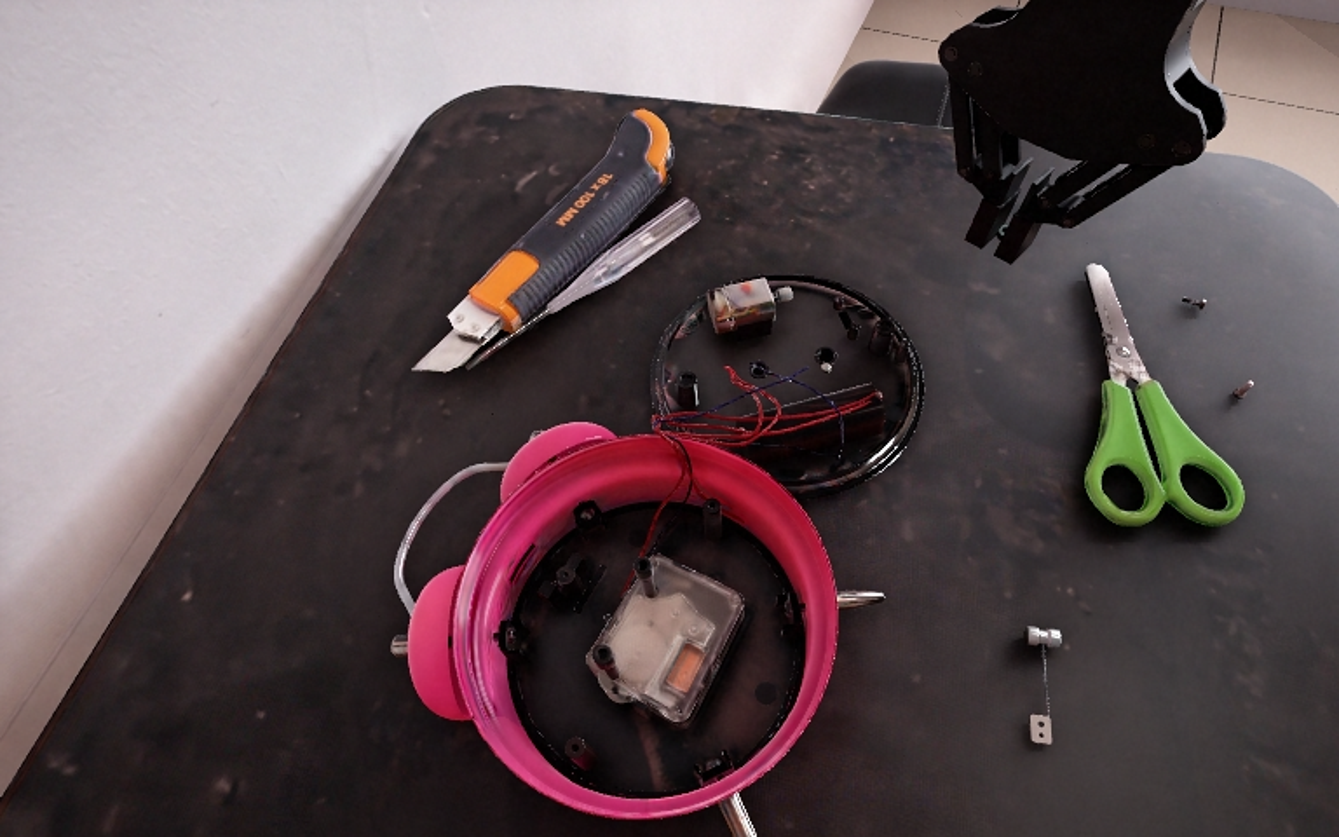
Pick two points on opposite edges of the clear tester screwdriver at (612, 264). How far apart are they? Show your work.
Real size ≈ 14.0 cm
Opposite edges: (465, 367), (697, 205)
Size in pixels = √((697 − 465)² + (367 − 205)²) = 283 px
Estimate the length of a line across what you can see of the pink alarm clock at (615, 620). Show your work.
Real size ≈ 11.8 cm
Opposite edges: (527, 784), (711, 442)
Size in pixels = √((711 − 527)² + (784 − 442)²) = 388 px
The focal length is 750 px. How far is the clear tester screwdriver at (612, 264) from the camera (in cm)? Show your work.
Depth = focal length × real size ÷ size in pixels = 750 × 14.0 ÷ 283 = 37.1 cm
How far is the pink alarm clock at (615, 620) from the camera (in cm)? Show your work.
Depth = focal length × real size ÷ size in pixels = 750 × 11.8 ÷ 388 = 22.8 cm
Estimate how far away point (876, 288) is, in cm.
35.8
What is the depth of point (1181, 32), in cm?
22.4
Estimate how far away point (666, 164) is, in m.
0.391
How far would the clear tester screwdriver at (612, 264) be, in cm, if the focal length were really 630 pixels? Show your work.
Depth = focal length × real size ÷ size in pixels = 630 × 14.0 ÷ 283 = 31.2 cm
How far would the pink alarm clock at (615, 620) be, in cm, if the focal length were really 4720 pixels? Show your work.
Depth = focal length × real size ÷ size in pixels = 4720 × 11.8 ÷ 388 = 143.5 cm
